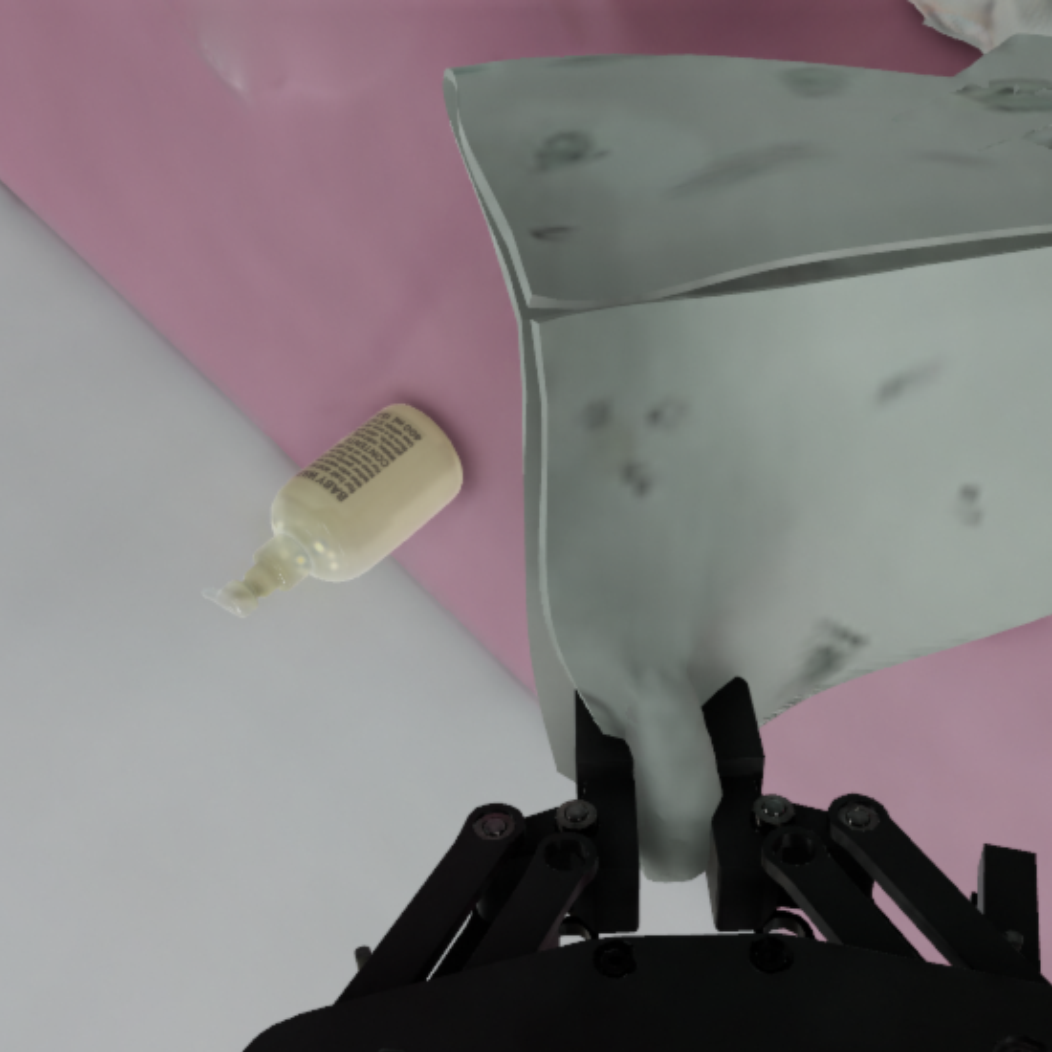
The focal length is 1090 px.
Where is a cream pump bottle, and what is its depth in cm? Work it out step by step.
Position in the image: (362, 496)
Edge pixels: (301, 547), (443, 433)
Span in the image = √((443 − 301)² + (547 − 433)²) = 182 px
True span ≈ 11.8 cm
Distance from the camera = focal length × true span / span in the image = 1090 × 11.8 / 182 = 70.7 cm
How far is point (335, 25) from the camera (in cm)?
53.1
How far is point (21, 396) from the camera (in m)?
0.818
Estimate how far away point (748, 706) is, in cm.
15.2
